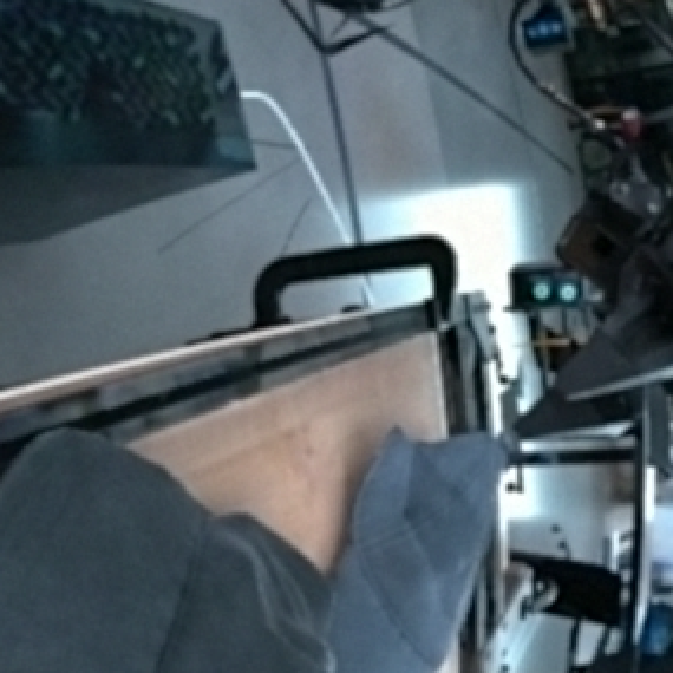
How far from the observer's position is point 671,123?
34.8cm

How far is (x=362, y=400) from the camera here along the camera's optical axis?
1.360 ft

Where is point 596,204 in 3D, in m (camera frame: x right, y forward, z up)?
(0.144, 0.367, 0.075)

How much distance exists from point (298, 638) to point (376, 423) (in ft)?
0.685

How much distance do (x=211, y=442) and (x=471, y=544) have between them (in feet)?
0.618

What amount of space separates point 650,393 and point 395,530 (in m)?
0.676

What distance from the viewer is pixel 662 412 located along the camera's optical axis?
89.7 cm

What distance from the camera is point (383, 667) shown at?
0.342 metres

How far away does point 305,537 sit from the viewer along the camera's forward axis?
13.53 inches

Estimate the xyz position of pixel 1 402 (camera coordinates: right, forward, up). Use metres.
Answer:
(-0.100, 0.193, -0.018)

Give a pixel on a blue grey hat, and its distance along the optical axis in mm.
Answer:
(416,489), 388 mm

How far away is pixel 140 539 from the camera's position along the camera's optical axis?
189 millimetres

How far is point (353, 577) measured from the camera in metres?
0.355

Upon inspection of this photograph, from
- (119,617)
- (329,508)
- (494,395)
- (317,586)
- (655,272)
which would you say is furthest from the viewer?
(494,395)

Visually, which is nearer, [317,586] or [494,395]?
[317,586]

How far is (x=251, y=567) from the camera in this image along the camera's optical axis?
224 mm

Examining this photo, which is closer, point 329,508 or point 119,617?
point 119,617

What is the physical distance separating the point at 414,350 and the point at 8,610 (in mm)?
385
